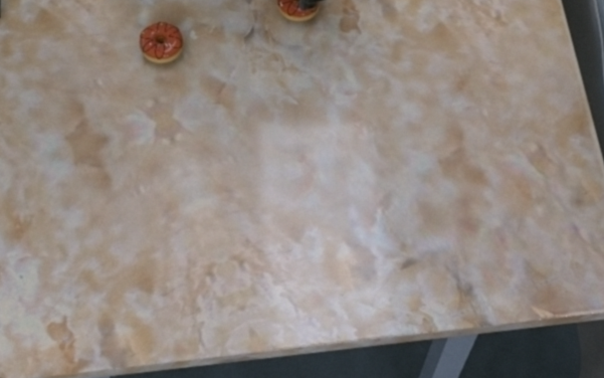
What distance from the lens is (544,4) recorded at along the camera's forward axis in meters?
1.68

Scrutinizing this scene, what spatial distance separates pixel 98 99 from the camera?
1.59 m

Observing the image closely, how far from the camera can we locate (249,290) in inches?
58.17

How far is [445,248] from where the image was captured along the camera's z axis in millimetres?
1513

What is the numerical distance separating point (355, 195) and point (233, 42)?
263 millimetres

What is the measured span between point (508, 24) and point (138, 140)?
50.0cm

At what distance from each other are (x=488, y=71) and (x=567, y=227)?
9.08 inches

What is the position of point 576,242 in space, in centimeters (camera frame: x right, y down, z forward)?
(32.3, 6.3, 152.4)

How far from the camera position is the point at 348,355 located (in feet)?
7.32

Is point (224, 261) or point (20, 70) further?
point (20, 70)

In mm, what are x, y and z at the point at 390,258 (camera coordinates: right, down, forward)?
(103, 82, 1504)

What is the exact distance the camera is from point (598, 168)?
1572 millimetres

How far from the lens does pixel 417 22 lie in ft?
5.45

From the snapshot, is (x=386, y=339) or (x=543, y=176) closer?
(x=386, y=339)

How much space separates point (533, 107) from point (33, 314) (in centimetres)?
66.1

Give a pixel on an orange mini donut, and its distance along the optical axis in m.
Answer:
(158, 36), 1.612 m

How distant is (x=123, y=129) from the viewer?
1569 millimetres

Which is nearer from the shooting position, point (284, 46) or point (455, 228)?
point (455, 228)
